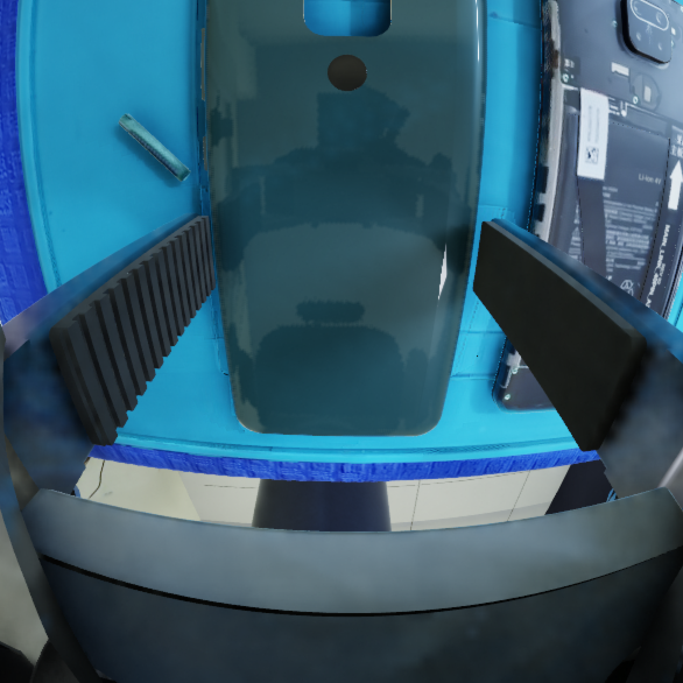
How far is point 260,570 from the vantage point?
1.8 cm

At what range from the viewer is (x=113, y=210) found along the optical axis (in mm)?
104

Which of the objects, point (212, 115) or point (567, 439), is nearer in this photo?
point (212, 115)

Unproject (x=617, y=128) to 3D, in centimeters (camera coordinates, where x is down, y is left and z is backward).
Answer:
(-6.2, -8.5, -8.4)

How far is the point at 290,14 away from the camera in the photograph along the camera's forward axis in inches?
2.81

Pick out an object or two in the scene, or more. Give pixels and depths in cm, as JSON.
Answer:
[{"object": "phone back cover", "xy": [395, 147], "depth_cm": 9.0}]

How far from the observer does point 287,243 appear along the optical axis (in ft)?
0.336

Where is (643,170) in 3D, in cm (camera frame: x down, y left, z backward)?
(-5.3, -9.8, -9.0)

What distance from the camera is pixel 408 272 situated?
0.107 m

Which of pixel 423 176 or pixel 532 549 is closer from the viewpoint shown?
pixel 532 549

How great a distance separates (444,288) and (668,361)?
7.6cm

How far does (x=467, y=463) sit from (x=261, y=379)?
10.1 centimetres

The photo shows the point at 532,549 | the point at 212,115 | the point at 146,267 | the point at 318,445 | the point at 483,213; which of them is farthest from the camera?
the point at 318,445

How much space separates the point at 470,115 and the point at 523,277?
4.7 cm

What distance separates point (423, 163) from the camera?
9.2 centimetres

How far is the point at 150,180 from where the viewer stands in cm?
10.0

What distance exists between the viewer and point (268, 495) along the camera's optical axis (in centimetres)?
43.6

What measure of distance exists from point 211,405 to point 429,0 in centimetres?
15.1
